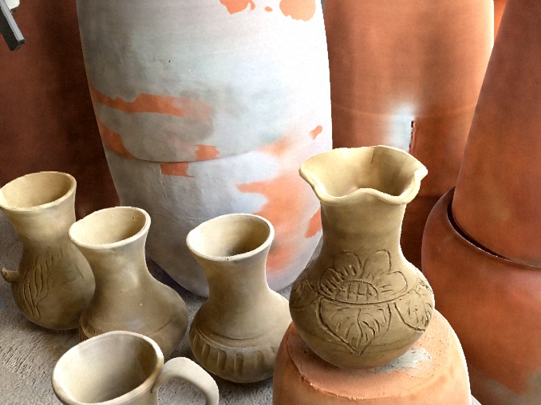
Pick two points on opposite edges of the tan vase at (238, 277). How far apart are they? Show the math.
Physical size ≈ 24.8 cm
Edge pixels: (236, 213), (242, 382)
Size in pixels = √((242 - 236)² + (382 - 213)²) = 169 px
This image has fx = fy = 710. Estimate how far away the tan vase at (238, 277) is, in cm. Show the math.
Distance = focal length × physical size / size in pixels = 710 × 24.8 / 169 = 104.2 cm
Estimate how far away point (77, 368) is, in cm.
78.2
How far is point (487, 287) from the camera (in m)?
1.06
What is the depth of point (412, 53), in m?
1.17
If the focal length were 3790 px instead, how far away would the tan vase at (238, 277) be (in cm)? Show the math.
Distance = focal length × physical size / size in pixels = 3790 × 24.8 / 169 = 556.2 cm
